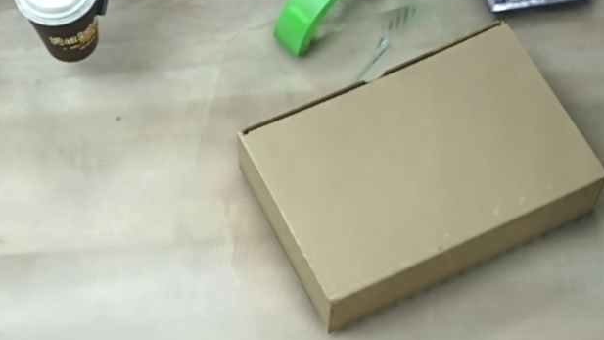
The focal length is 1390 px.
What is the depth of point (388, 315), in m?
1.445
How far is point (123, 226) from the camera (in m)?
1.498
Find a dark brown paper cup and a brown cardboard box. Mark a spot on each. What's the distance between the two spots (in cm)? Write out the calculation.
Dark brown paper cup: pixel (71, 39), depth ≈ 148.1 cm
Brown cardboard box: pixel (419, 158), depth ≈ 142.9 cm
Offset across the image ≈ 38.6 cm
Depth offset = 148.1 - 142.9 = 5.2 cm
Total distance = sqrt(offset across the image^2 + depth offset^2) = sqrt(38.6^2 + 5.2^2) = 38.9 cm
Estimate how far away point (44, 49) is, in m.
1.600
